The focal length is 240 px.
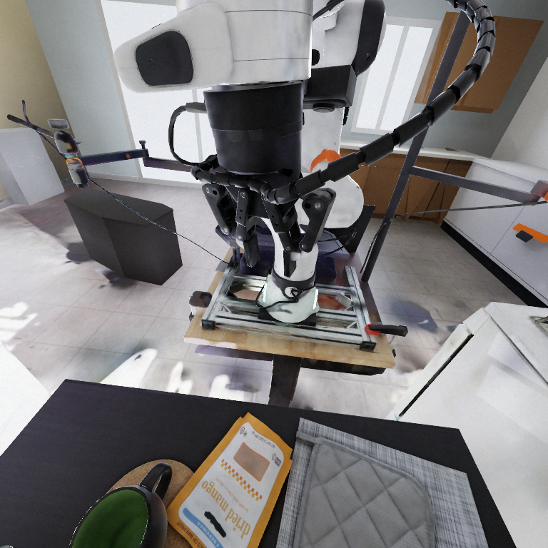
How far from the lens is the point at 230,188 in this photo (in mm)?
238

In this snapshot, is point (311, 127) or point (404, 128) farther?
point (311, 127)

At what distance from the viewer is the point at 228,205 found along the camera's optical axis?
10.76 inches

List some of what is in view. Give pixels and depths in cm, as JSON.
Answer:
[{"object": "dried mango package", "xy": [253, 454], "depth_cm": 42.2}, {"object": "grey woven placemat", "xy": [461, 511], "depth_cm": 41.6}]

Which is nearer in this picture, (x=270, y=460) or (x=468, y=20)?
(x=270, y=460)

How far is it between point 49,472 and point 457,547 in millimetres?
695

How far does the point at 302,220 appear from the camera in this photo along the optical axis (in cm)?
52.3

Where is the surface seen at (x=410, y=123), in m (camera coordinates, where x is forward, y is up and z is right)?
(0.122, 0.078, 0.070)

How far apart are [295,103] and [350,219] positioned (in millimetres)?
358

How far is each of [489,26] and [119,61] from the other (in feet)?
0.743

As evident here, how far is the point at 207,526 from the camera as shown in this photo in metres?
0.371

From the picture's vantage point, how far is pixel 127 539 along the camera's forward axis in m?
0.352

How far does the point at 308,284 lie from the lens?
626mm

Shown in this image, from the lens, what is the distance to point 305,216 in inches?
20.04

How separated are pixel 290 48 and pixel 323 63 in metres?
0.468

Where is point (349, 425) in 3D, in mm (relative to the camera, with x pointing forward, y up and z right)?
(516, -329, 165)

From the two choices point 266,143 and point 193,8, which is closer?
point 193,8

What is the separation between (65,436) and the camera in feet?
1.516
